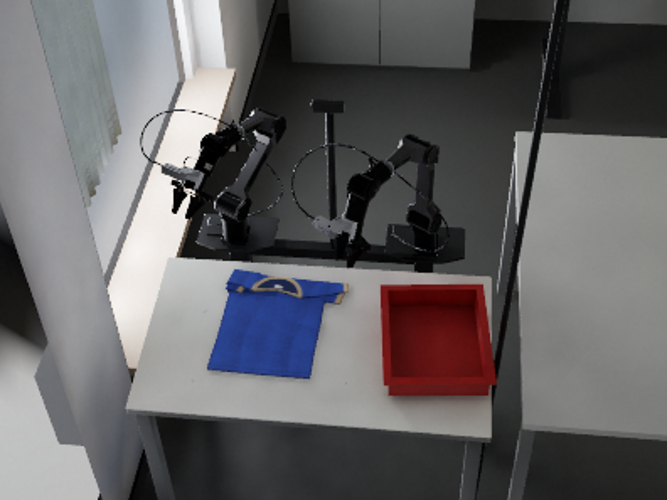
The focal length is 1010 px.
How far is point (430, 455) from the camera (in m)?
3.470
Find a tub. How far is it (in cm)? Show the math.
Location: (416, 354)
Opposite edges: (382, 340), (490, 340)
Span in the image = 490 - 382 = 108 px
Actual span ≈ 29.2 cm
Distance from the camera = focal length × actual span / span in the image = 1010 × 29.2 / 108 = 273.1 cm
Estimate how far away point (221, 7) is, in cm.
422.3
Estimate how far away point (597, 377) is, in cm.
271.7
